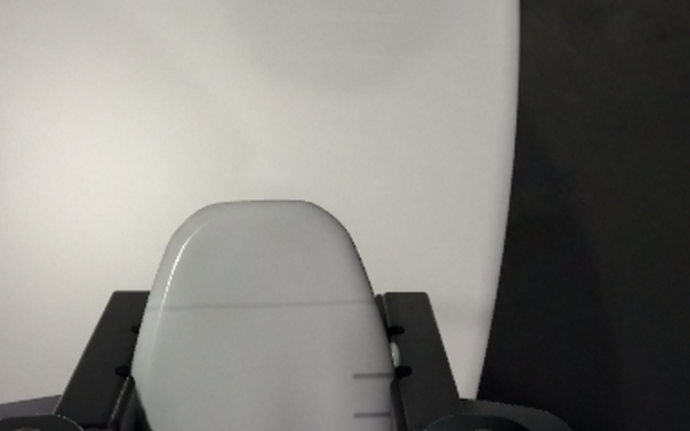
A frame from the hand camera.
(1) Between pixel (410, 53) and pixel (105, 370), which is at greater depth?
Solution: Pixel (410, 53)
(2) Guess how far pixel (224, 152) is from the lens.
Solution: Roughly 237 millimetres
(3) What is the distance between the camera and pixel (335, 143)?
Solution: Roughly 238 millimetres
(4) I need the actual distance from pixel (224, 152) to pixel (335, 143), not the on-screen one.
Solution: Roughly 28 millimetres
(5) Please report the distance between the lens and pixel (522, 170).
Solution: Roughly 1318 millimetres
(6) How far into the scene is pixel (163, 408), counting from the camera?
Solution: Roughly 102 millimetres
